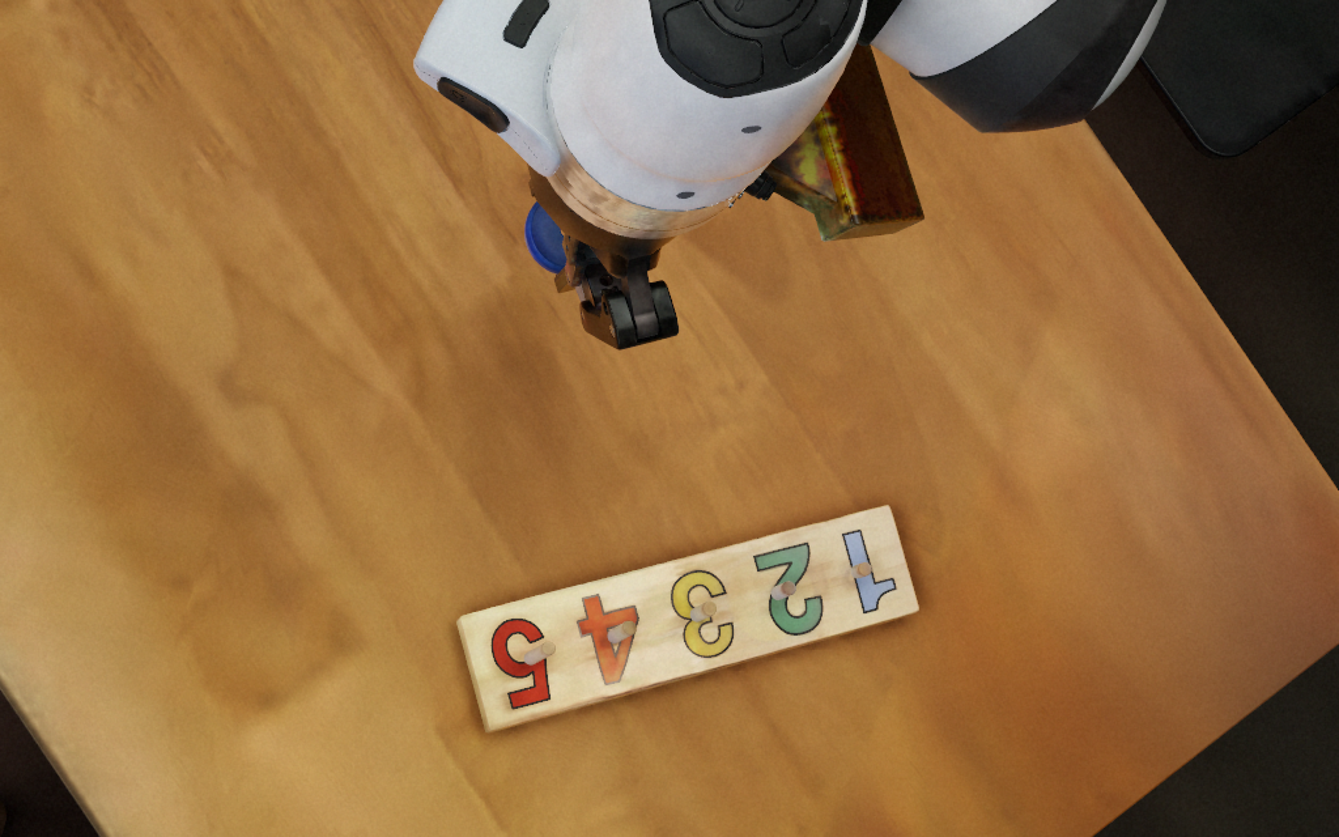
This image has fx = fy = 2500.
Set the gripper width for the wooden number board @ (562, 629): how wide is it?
2.1 inches
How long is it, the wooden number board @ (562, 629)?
8.6 inches
